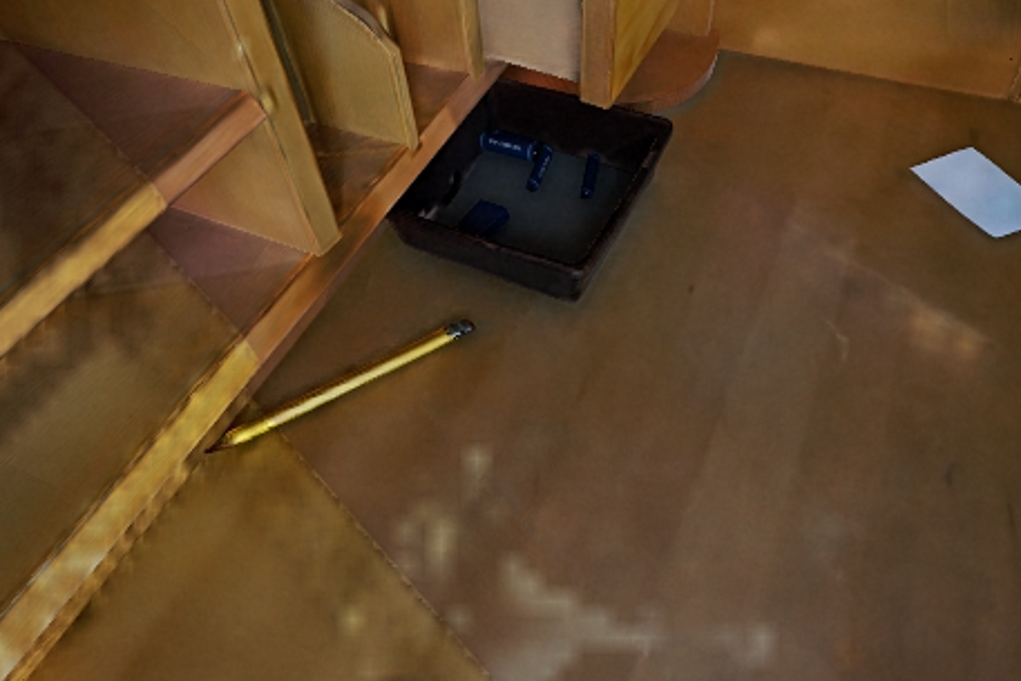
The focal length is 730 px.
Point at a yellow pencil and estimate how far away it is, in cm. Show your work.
Pixel: (327, 396)
Edges: (205, 451), (473, 321)
Span in the image = sqrt((473 - 205)^2 + (451 - 321)^2) = 298 px
Real span ≈ 17.8 cm
Depth = focal length * real span / span in the image = 730 * 17.8 / 298 = 43.6 cm
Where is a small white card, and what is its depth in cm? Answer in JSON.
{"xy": [970, 181], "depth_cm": 55.6}
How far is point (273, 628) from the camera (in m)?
0.370
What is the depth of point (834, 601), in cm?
36.5
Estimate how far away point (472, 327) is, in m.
0.486
